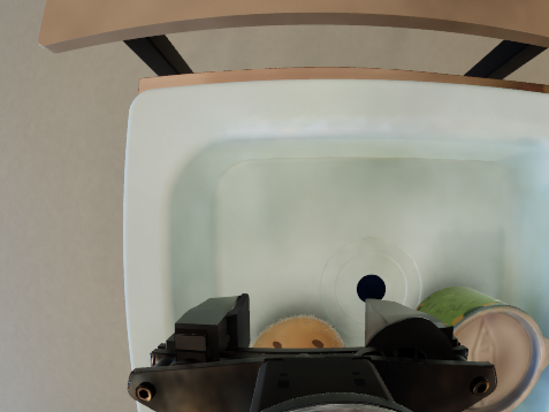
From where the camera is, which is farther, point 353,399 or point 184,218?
point 184,218

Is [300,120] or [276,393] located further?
[300,120]

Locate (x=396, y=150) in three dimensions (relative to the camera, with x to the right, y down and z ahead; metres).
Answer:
(0.065, -0.030, 0.195)

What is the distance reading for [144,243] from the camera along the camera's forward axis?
0.558 ft

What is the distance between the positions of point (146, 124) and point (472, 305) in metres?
0.181

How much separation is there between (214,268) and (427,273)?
12.9 centimetres

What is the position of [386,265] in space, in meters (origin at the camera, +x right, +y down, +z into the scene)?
(0.067, 0.036, 0.221)

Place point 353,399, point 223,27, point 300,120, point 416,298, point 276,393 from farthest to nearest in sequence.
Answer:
point 223,27
point 416,298
point 300,120
point 276,393
point 353,399

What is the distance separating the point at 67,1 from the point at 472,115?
0.349 m

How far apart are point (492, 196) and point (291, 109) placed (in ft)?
0.471

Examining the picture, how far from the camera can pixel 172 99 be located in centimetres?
17.1

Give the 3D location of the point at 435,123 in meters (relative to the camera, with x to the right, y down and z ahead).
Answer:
(0.074, -0.038, 0.162)

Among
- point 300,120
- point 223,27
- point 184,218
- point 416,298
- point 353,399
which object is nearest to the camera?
point 353,399

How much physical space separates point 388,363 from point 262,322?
0.143m

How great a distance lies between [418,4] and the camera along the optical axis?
0.265m

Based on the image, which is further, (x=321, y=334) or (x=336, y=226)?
(x=336, y=226)

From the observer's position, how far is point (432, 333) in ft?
0.318

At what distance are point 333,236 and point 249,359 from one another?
138 millimetres

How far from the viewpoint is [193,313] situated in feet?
0.393

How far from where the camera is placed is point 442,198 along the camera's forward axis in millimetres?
218

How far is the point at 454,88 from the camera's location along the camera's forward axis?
0.162m

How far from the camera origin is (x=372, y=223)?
0.221m

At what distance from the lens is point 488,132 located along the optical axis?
6.32 inches
